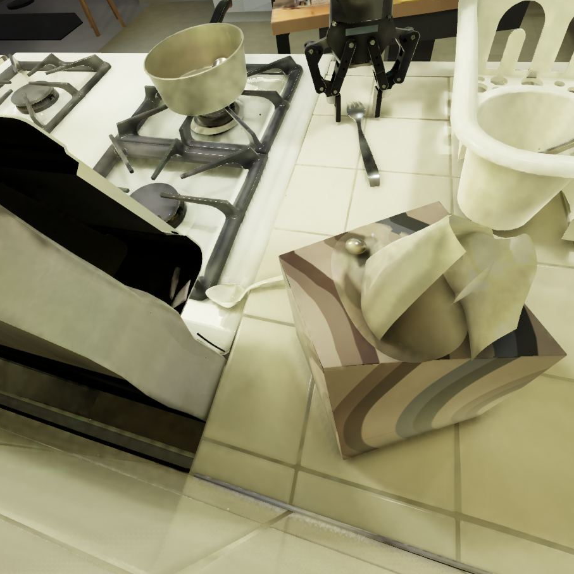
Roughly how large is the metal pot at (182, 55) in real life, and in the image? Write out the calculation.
True size ~ 14.4 cm
Edges: (160, 96), (243, 40)
Size in pixels = sqrt((243 - 160)**2 + (96 - 40)**2) = 100 px
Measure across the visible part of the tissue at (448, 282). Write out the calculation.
True size ~ 7.3 cm
Edges: (365, 264), (525, 300)
Size in pixels = sqrt((525 - 365)**2 + (300 - 264)**2) = 164 px
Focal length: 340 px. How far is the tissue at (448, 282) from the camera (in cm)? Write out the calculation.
Depth = focal length * true size / size in pixels = 340 * 7.3 / 164 = 15.1 cm
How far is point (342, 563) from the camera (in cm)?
11.8
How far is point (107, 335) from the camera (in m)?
0.16
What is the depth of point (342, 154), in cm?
44.7
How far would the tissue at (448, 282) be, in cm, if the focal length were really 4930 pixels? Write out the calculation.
Depth = focal length * true size / size in pixels = 4930 * 7.3 / 164 = 219.4 cm
